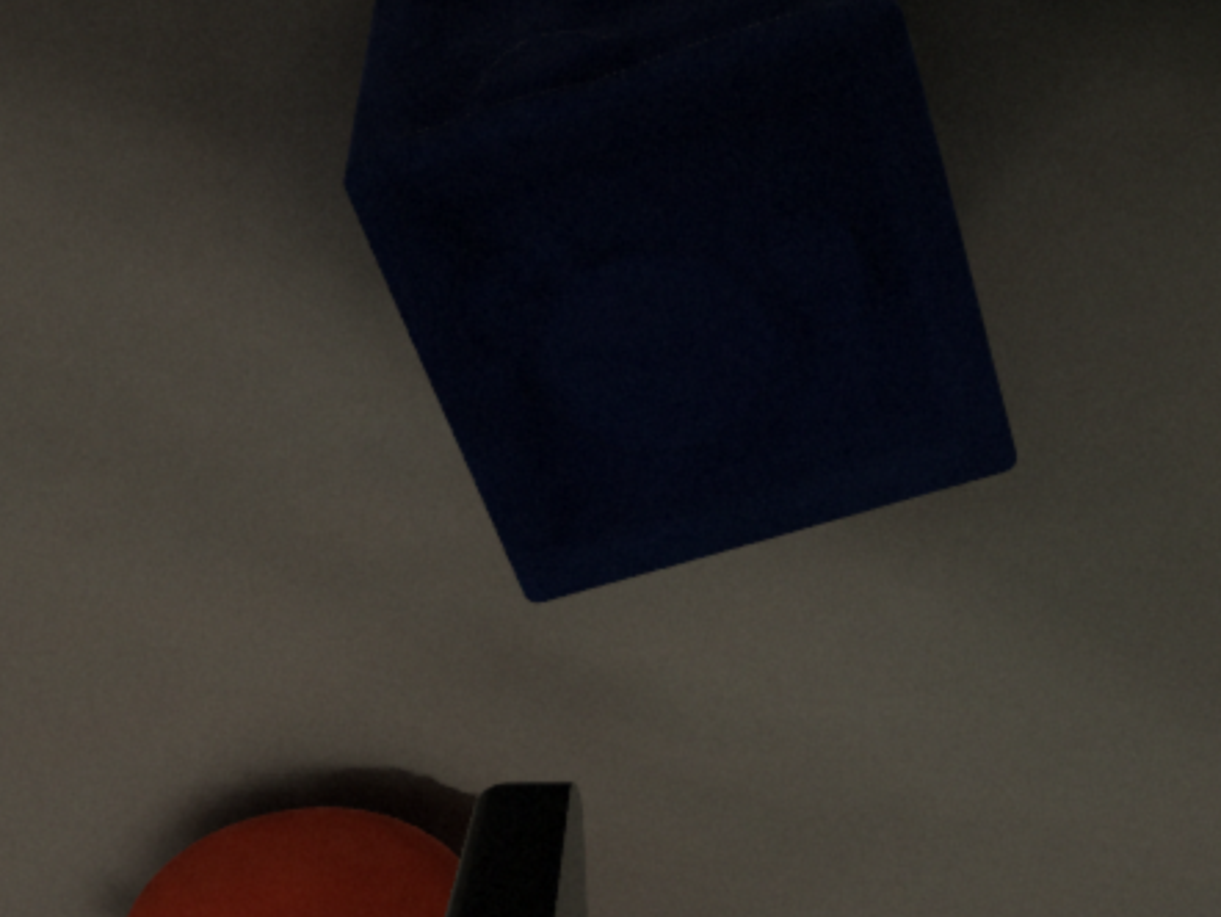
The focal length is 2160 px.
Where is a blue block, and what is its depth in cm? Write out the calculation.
Location: (642, 307)
Edges: (402, 317), (938, 147)
Apparent size = √((938 − 402)² + (317 − 147)²) = 562 px
Real size ≈ 5.4 cm
Distance from the camera = focal length × real size / apparent size = 2160 × 5.4 / 562 = 20.8 cm
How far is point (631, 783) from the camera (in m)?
0.31
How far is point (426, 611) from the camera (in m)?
0.30
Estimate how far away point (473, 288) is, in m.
0.21
